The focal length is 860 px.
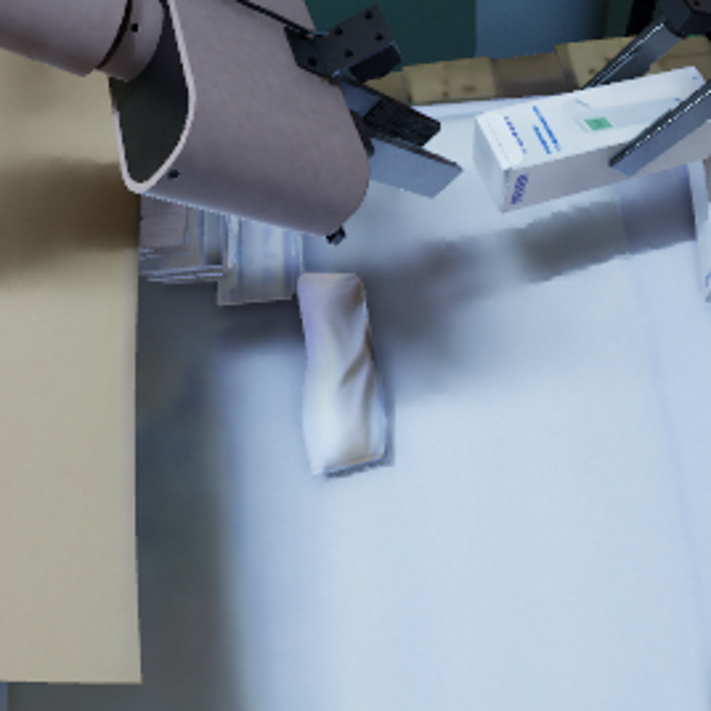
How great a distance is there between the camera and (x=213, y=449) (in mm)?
584

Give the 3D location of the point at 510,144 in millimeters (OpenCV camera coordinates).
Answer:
(88, -119, 468)

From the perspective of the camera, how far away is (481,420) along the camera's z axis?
572 mm

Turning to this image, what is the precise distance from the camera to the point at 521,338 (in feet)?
1.947

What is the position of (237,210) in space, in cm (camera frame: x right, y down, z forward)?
(-4.8, -5.7, 33.8)

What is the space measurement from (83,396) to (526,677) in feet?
1.016

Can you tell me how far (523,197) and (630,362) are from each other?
16.1 centimetres

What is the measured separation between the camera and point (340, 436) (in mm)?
555

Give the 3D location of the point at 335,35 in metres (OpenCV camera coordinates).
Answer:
(-0.010, -0.147, 0.376)

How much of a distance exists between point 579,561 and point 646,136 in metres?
0.267

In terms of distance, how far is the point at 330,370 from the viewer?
56.8 cm

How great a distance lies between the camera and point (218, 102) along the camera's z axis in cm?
30.3

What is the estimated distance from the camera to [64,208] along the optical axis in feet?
1.456

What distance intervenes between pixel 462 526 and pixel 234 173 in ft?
1.023

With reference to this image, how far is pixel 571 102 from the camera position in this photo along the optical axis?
1.590 feet

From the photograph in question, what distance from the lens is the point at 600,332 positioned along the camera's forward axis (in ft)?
1.935
